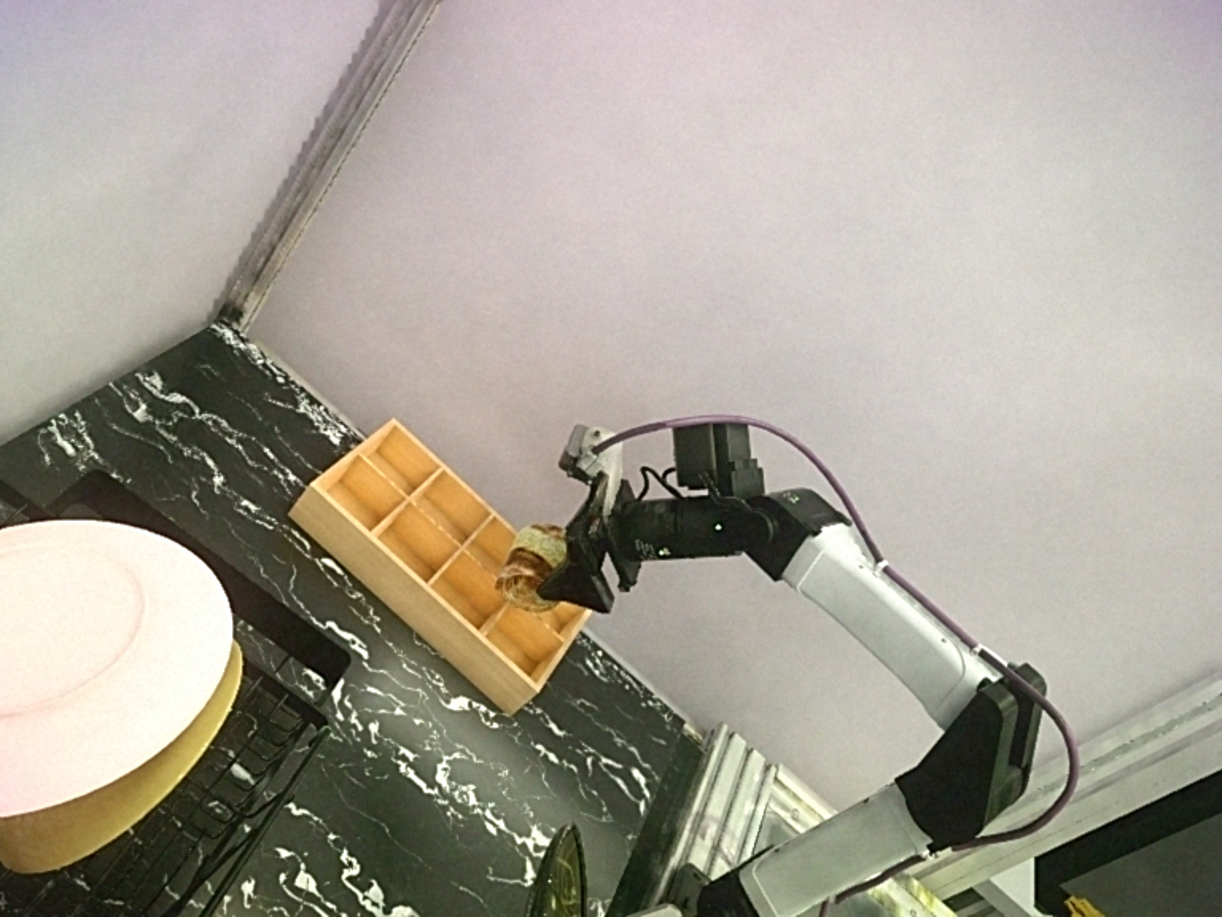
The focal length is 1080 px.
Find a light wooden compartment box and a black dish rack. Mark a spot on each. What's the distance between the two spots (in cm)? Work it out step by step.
Light wooden compartment box: pixel (417, 567), depth: about 115.8 cm
Black dish rack: pixel (256, 600), depth: about 92.9 cm
Gap across the image: about 9.7 cm
Depth gap = 115.8 - 92.9 = 22.9 cm
Distance = sqrt(gap across the image^2 + depth gap^2) = sqrt(9.7^2 + 22.9^2) = 24.9 cm
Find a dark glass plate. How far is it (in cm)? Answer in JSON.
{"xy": [564, 874], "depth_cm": 64.4}
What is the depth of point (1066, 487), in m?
1.055
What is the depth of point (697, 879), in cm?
112.3
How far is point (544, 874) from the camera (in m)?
0.550
